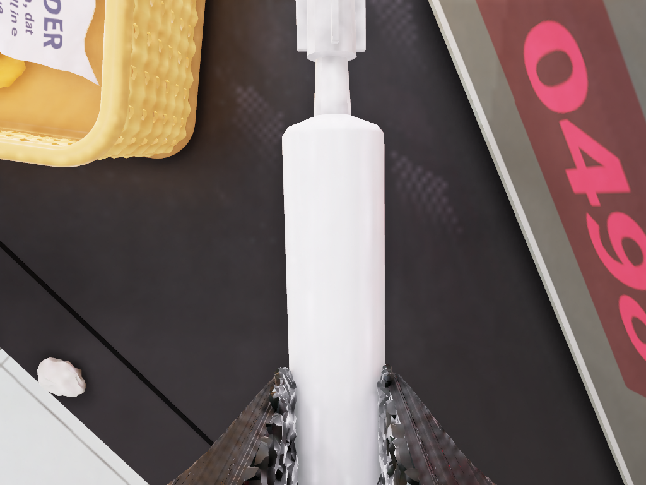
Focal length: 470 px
[request] Please determine whether the point at (55, 429) is closer to the camera than the point at (636, 271).
[reply] no
[request] which one closer to camera, the point at (375, 170) or the point at (98, 477)?
[reply] the point at (375, 170)
[request] From the camera's viewpoint, is the point at (32, 380) closer in than the point at (487, 3)?
[reply] no
[request] Compute the norm of the vector from the point at (98, 477) to the point at (55, 429).
[reply] 14.2cm
[request] How much distance separates the camera from the point at (34, 451)?
[reply] 103.6cm
